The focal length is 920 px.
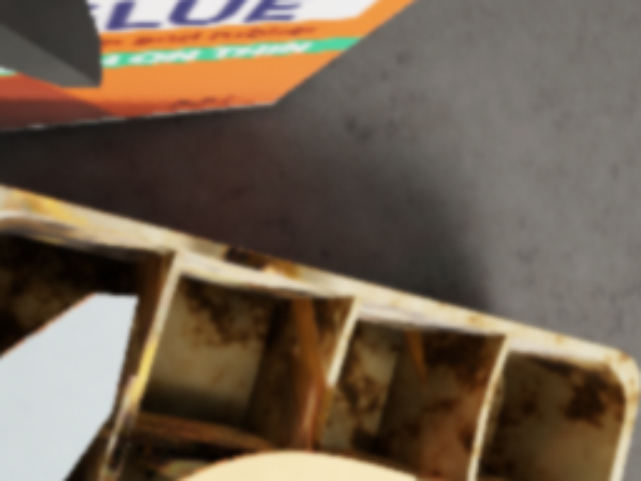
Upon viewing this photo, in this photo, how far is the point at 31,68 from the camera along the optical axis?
6.78 inches

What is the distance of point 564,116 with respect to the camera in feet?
1.76

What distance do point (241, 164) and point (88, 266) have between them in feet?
0.30

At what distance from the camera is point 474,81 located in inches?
20.39

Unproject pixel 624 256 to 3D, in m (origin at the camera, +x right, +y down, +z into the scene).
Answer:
(0.185, 0.009, 0.544)

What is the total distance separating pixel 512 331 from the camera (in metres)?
0.38

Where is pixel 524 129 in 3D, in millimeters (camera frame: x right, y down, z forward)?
(117, -64, 527)

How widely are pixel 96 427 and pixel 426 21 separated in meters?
0.30

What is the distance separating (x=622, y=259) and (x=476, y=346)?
18.7 cm

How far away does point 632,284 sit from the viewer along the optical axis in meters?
0.55

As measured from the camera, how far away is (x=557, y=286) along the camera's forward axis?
1.729ft

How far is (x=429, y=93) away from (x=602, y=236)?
0.449 feet

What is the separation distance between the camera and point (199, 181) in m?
0.46

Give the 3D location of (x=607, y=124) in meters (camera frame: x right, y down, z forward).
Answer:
(0.173, -0.071, 0.546)

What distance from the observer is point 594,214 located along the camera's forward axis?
1.768 feet

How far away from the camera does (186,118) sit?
464 millimetres

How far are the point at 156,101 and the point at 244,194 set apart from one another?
0.224 feet
